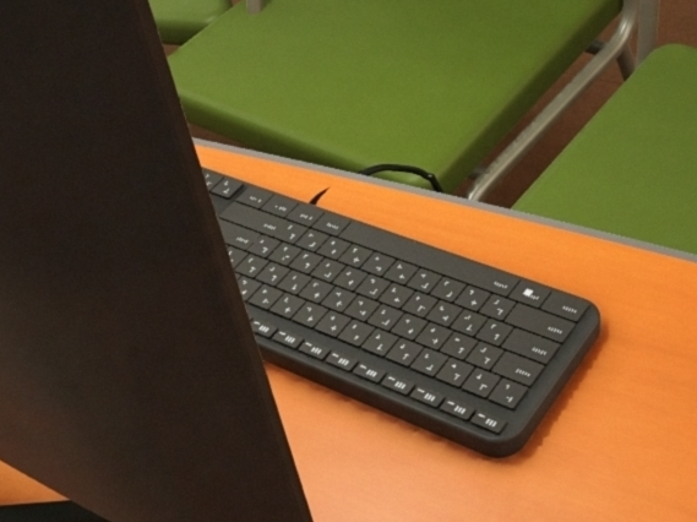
Input: Okay, how far behind the surface at <66, 348> does the keyboard at <380, 346> sit in cm?
Output: 26.9 cm
Input: In terms of distance to the camera, which is greater: the surface at <77, 120> or the surface at <211, 178>?
Output: The surface at <211, 178>
Input: If I drew a straight line from the keyboard at <380, 346> to the surface at <206, 172>, how long would it be in cm?
Output: 23.4 cm
Input: How much extra distance from the camera does the surface at <206, 172> have compared with the surface at <126, 485> in cm?
Output: 35.7 cm
Input: Tell me the distance from the camera to the surface at <223, 476>. In cm, please.
Output: 56.8 cm
Input: dist the surface at <66, 348> to the surface at <341, 60> in cm?
Output: 106.3 cm
Input: Depth estimate for the surface at <341, 60>, please. In cm, please.
Output: 155.9 cm
Input: How much is the distance from the surface at <126, 485> to the surface at <77, 120> in cm?
Output: 23.0 cm
